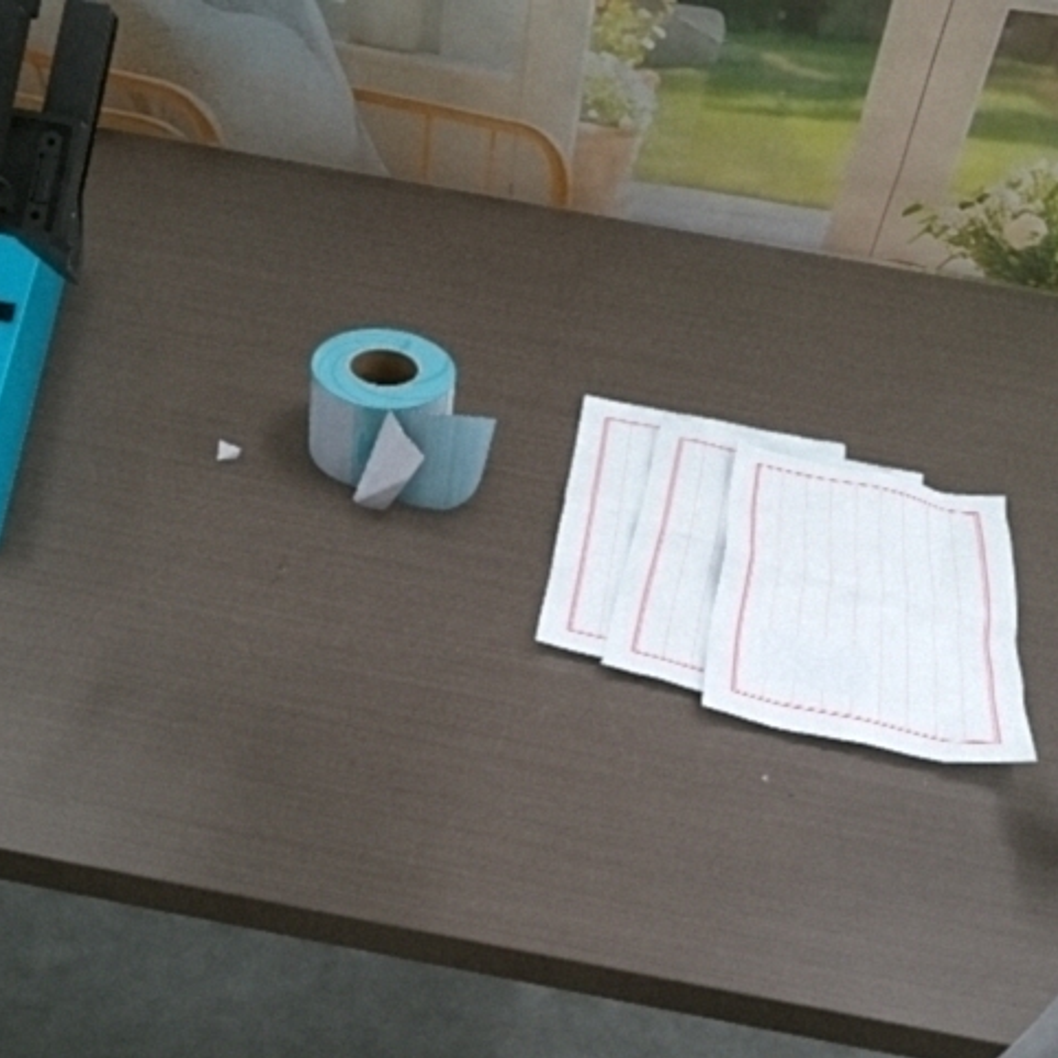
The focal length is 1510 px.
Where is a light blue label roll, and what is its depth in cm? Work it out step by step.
Location: (400, 383)
Edges: (312, 390), (488, 441)
Span in the image = sqrt((488 - 312)^2 + (441 - 390)^2) = 183 px
Real span ≈ 11.0 cm
Depth = focal length * real span / span in the image = 1510 * 11.0 / 183 = 90.8 cm
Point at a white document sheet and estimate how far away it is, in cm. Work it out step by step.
Location: (896, 628)
Edges: (720, 575), (1016, 635)
Span in the image = sqrt((1016 - 720)^2 + (635 - 575)^2) = 302 px
Real span ≈ 17.8 cm
Depth = focal length * real span / span in the image = 1510 * 17.8 / 302 = 89.0 cm
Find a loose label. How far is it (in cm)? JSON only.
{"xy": [402, 457], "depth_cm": 87.7}
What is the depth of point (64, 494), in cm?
88.7
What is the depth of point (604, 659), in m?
0.822
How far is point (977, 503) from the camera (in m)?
0.974
